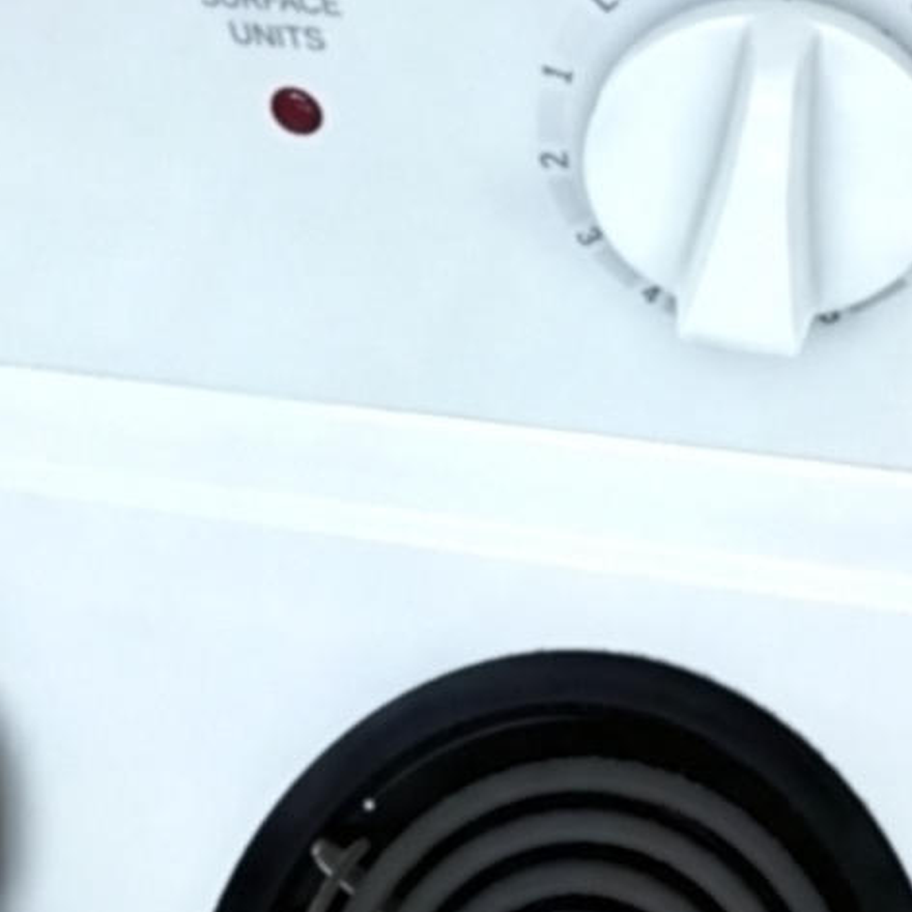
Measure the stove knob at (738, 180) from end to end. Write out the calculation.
Actual span ≈ 5.0 cm
Edge pixels: (628, 262), (908, 55)
Apparent span = √((908 - 628)² + (262 - 55)²) = 348 px
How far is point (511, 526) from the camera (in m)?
0.33
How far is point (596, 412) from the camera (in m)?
0.21
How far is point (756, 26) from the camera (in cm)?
14.3
